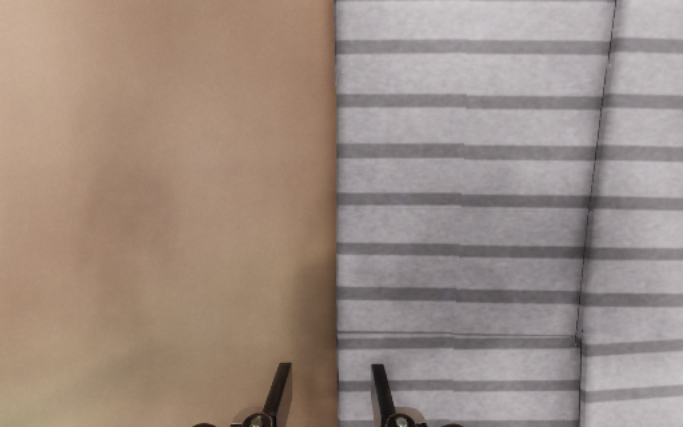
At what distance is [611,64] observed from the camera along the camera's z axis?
14.8 centimetres

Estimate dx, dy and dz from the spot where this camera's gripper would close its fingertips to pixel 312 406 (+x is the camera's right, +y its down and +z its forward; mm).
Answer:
(-13, 27, 18)

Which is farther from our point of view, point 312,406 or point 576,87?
point 312,406

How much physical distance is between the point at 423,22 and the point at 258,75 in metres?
0.090

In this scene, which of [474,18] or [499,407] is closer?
[474,18]

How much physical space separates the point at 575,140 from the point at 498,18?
7.6 cm

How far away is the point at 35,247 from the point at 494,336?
270 millimetres

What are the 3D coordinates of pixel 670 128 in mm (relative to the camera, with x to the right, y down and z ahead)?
(169, -43, 151)

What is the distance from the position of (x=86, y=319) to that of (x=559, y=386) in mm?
282

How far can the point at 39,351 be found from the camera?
0.178 meters

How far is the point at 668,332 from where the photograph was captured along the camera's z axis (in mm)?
164

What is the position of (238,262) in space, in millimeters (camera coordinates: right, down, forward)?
(-60, 28, 171)

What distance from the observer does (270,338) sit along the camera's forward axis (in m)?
0.176

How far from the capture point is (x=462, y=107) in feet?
0.509

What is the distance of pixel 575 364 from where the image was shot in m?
0.171

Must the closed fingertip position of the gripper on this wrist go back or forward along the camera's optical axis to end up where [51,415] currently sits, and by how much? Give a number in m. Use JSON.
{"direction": "forward", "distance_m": 0.020}

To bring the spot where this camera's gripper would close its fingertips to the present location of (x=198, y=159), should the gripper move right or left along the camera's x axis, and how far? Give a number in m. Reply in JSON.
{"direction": "left", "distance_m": 0.075}

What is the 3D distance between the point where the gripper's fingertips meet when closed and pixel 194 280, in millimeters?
97

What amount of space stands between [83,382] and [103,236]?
0.304 feet

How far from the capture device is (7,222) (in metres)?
0.169

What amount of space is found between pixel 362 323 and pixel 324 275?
0.035 m

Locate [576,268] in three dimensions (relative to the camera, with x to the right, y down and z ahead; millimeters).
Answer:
(131, 31, 164)

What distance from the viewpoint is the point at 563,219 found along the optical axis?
16.1 cm

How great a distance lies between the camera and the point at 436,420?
0.176 meters
